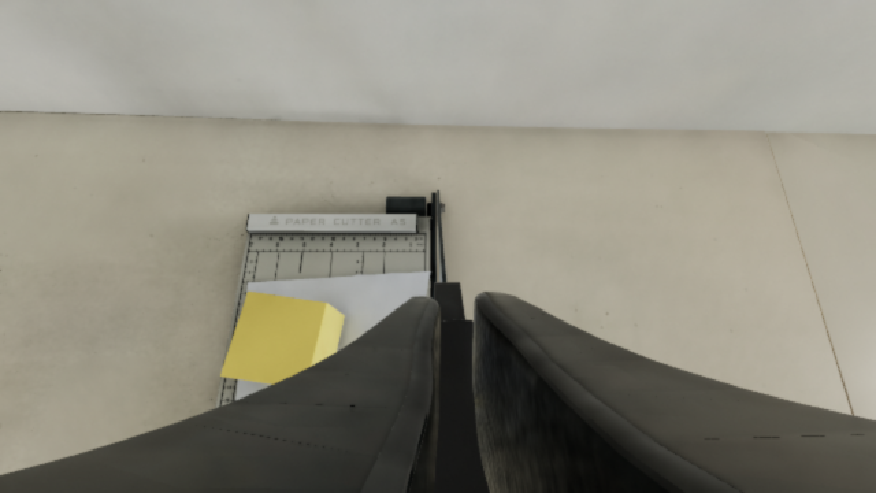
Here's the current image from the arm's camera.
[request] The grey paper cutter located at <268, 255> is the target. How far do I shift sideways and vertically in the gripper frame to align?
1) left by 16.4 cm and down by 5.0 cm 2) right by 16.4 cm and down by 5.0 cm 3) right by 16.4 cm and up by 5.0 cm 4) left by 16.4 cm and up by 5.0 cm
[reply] 1)
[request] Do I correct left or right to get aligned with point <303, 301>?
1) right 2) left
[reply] 2)
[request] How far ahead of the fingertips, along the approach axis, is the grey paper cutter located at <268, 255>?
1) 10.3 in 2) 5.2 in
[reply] 1)
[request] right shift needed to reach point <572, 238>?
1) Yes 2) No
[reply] 1)
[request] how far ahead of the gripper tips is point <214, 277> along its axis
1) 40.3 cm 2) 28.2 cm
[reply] 2)
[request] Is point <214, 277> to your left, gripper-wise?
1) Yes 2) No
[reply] 1)
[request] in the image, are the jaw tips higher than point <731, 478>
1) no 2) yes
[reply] 2)
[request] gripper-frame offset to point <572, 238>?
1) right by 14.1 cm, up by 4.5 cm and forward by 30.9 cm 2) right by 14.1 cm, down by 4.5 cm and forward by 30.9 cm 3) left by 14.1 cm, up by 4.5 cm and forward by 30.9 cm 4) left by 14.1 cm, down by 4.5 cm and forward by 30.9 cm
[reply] 2)
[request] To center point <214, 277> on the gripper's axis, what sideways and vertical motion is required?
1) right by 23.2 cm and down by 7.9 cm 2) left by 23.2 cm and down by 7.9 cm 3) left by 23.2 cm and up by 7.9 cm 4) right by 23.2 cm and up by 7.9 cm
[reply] 2)
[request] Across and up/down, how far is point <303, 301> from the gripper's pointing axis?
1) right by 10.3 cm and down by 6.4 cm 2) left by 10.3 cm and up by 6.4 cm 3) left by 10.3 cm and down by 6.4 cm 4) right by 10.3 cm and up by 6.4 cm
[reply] 3)
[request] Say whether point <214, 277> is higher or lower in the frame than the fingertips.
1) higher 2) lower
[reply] 1)
